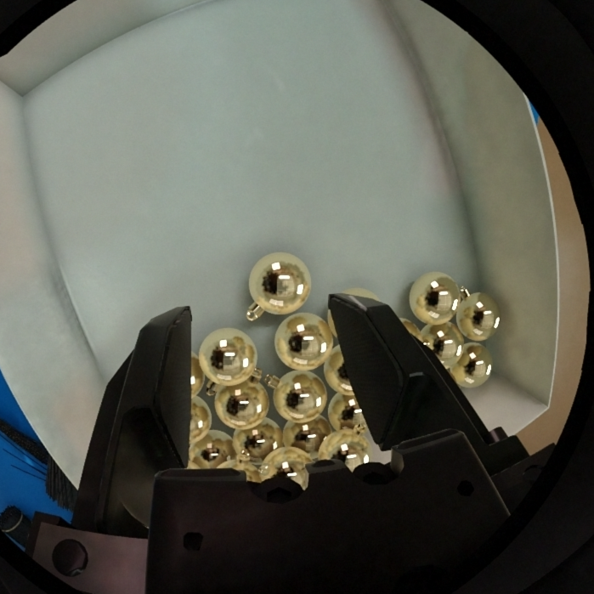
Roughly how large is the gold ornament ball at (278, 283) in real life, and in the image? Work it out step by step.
True span ≈ 3.0 cm
Edges: (278, 252), (278, 314)
Apparent span = 314 - 252 = 62 px
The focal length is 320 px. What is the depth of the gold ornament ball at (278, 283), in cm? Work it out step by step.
Distance from the camera = focal length × true span / apparent span = 320 × 3.0 / 62 = 15.5 cm
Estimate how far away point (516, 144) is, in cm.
11.8
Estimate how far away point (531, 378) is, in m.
0.154
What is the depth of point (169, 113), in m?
0.151
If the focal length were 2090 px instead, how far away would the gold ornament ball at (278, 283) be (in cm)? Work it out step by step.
Distance from the camera = focal length × true span / apparent span = 2090 × 3.0 / 62 = 101.1 cm
